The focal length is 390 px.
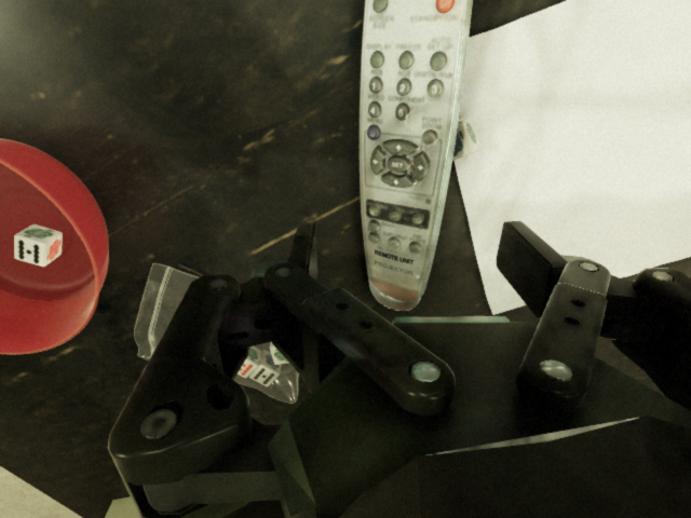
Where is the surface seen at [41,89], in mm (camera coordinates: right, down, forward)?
(-151, -84, 194)

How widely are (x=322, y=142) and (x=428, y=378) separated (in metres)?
0.162

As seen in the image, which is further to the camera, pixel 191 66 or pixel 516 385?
pixel 191 66

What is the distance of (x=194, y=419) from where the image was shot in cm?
7.1

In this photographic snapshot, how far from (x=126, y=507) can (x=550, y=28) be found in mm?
469

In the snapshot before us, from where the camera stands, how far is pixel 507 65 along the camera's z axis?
0.190 meters

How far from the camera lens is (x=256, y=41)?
0.610 feet

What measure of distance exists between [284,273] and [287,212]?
118 mm

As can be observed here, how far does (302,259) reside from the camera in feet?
0.425

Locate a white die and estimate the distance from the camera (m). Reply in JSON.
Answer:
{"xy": [46, 247], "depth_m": 0.214}

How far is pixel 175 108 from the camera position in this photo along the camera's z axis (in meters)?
0.200

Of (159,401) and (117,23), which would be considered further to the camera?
(117,23)

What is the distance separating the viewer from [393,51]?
0.560ft

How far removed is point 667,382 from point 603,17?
0.166 meters

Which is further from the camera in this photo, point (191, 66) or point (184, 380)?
point (191, 66)

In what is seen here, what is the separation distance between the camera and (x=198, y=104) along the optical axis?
0.199 meters

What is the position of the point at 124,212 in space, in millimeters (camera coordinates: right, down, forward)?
(-128, -27, 226)

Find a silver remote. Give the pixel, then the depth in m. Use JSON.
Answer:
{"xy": [415, 187], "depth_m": 0.194}

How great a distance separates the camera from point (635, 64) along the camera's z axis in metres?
0.190
